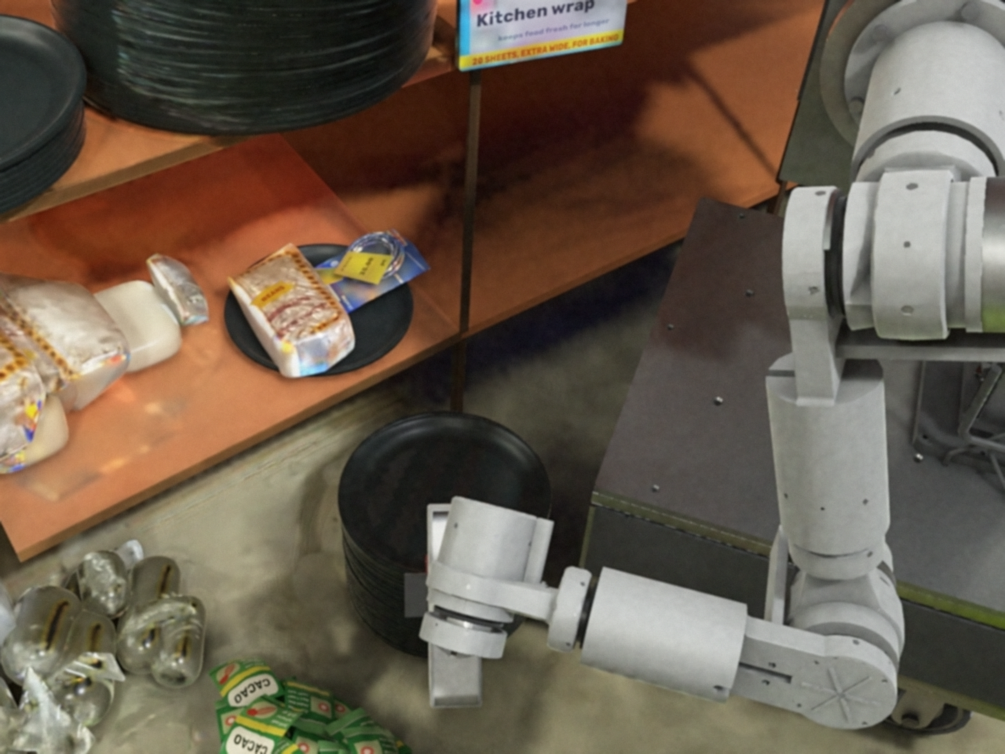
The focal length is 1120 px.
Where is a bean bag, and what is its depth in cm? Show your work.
Location: (34, 305)
Endpoints: (33, 277), (108, 387)
Span in pixels = sqrt((108 - 33)^2 + (387 - 277)^2) = 133 px
Actual span ≈ 17.1 cm
Depth = focal length * actual span / span in pixels = 1120 * 17.1 / 133 = 144.0 cm
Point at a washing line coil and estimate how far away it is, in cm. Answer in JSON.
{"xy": [382, 266], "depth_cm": 156.5}
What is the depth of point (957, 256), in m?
0.61
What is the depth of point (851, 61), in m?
0.80
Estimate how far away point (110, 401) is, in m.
1.45
